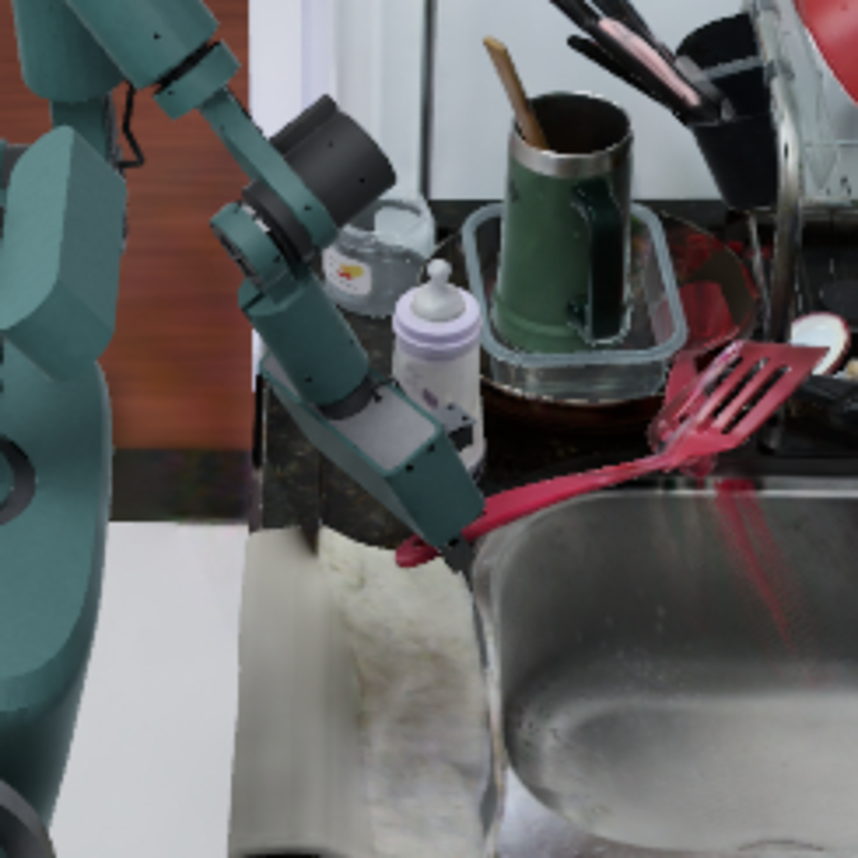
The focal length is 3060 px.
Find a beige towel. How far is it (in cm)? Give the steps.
Position in the image: (316, 656)
Edges: (234, 717), (490, 717)
Apparent size = 490 - 234 = 256 px
Actual size ~ 16.4 cm
Distance from the camera = focal length * actual size / apparent size = 3060 * 16.4 / 256 = 196.0 cm
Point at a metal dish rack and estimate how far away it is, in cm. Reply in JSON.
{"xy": [737, 229], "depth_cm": 232.1}
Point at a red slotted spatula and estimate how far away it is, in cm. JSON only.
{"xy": [803, 355], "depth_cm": 195.2}
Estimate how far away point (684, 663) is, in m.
2.255
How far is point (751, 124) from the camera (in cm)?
207.9
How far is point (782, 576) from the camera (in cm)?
220.7
